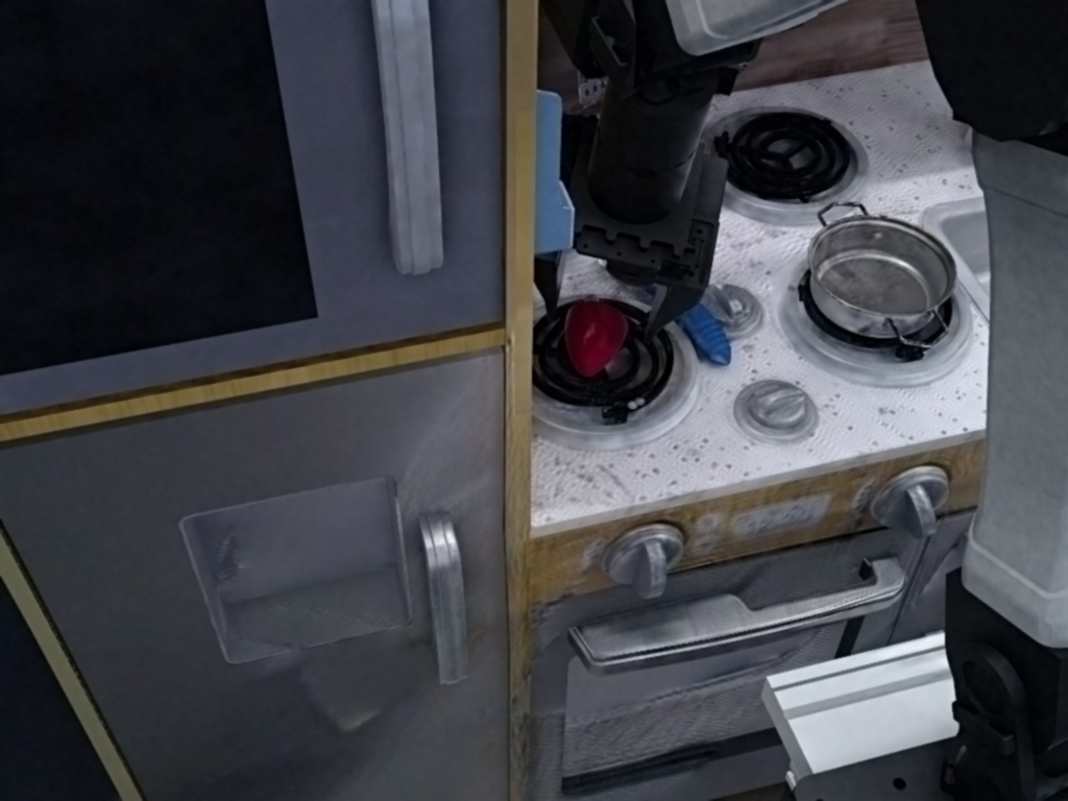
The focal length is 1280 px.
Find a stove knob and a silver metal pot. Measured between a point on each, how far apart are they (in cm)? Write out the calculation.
Stove knob: at (769, 401), depth ≈ 81.7 cm
Silver metal pot: at (896, 281), depth ≈ 88.8 cm
Gap across the image ≈ 13.2 cm
Depth gap = 88.8 − 81.7 = 7.1 cm
Total distance = √(gap across the image² + depth gap²) = √(13.2² + 7.1²) = 15.0 cm
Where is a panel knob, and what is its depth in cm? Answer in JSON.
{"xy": [906, 501], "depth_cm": 85.2}
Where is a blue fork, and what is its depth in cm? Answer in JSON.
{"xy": [715, 348], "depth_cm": 85.7}
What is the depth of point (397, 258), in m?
0.556
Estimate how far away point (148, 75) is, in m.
0.485
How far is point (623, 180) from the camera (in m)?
0.705
